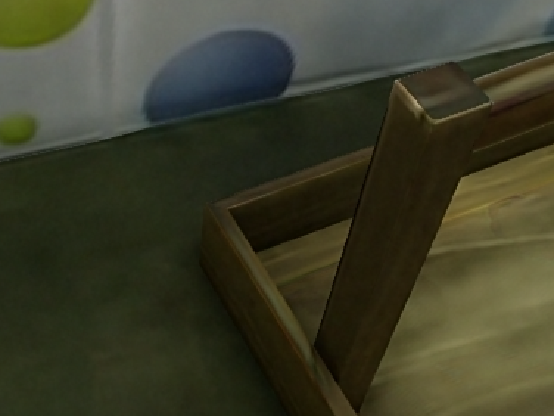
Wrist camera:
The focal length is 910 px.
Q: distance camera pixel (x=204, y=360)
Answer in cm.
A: I'd estimate 34.1 centimeters.
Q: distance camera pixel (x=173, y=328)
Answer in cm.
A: I'd estimate 34.9 centimeters.
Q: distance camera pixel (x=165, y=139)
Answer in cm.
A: I'd estimate 41.1 centimeters.
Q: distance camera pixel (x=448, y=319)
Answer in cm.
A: I'd estimate 36.1 centimeters.
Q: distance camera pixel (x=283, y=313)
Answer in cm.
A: I'd estimate 31.1 centimeters.
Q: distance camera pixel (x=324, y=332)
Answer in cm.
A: I'd estimate 29.5 centimeters.
